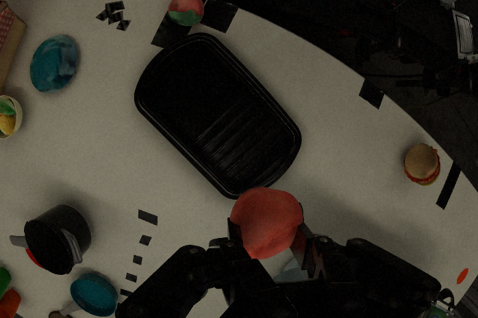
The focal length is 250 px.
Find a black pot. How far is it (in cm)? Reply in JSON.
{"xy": [67, 241], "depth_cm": 34.2}
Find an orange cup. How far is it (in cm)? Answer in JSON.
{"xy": [11, 298], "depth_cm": 47.3}
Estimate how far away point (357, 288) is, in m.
0.076
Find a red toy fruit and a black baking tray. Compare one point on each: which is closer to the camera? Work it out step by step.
Red toy fruit: pixel (272, 213), depth ≈ 14.2 cm
Black baking tray: pixel (200, 111), depth ≈ 36.0 cm
Compare the depths: 14.2 < 36.0
Closer to the camera: red toy fruit
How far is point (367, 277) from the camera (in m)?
0.105
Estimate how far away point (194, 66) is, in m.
0.337
